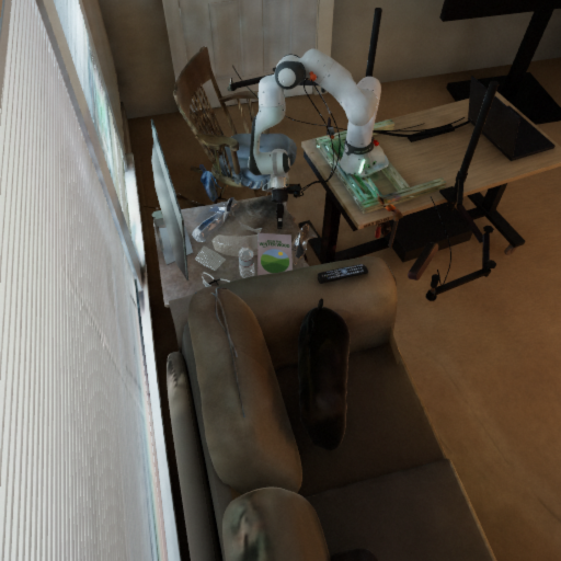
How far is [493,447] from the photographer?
243.8 cm

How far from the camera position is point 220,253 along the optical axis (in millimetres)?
2388

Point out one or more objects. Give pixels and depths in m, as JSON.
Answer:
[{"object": "monitor", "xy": [175, 242], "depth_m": 2.064}, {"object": "dark sofa pillow", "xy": [320, 356], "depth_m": 1.865}, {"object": "rocking chair", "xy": [199, 73], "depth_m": 2.788}, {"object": "laptop", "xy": [511, 130], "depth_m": 2.421}, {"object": "sofa back cushion", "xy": [243, 373], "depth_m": 1.729}]

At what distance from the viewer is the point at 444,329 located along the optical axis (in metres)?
2.804

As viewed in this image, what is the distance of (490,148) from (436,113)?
0.356 m

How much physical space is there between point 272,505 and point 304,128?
9.502 feet

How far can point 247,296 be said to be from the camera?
6.787ft

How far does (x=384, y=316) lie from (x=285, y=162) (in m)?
0.789

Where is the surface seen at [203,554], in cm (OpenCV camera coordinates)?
(-22.6, 80.1, 155.1)

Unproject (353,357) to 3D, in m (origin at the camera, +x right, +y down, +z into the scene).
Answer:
(0.304, 0.322, 2.215)

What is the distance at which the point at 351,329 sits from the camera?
7.040 feet

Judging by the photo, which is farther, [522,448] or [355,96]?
[522,448]

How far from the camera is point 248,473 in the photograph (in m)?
1.587

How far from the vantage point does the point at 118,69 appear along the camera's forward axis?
3.543 metres

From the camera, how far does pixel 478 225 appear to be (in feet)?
10.665

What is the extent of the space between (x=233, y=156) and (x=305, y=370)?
134.3 cm

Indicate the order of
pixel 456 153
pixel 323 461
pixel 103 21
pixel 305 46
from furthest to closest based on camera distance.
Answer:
1. pixel 305 46
2. pixel 103 21
3. pixel 456 153
4. pixel 323 461

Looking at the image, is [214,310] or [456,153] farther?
[456,153]
